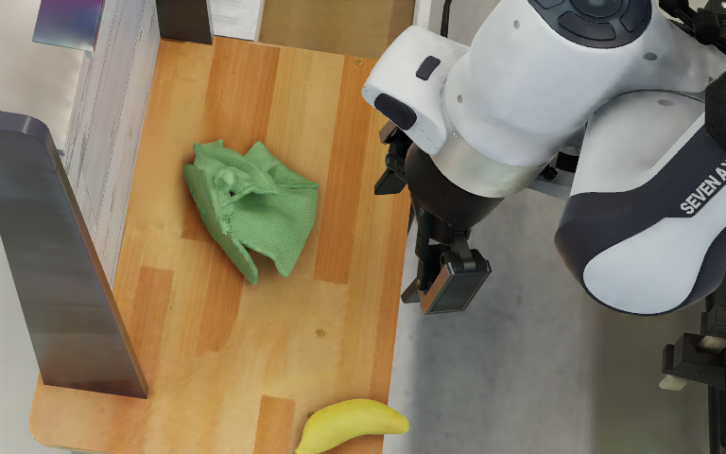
Camera-to-green towel near 267,189 range? Give it in m. Just the number.
1.25
Point 526,148 further away than the yellow banana near 324,431? Answer yes or no.
No
Checking: how far is point 377,271 from my camera right now? Give it in m. Just the number.
1.30
Is the separation between point 302,184 and the camera under 0.9 m? Answer yes or no.
No
Would point 236,439 be more than 0.7 m from the camera in this shot? Answer yes or no.
Yes
Give me the depth of point 98,239. Give it in m. Just the number.
1.18
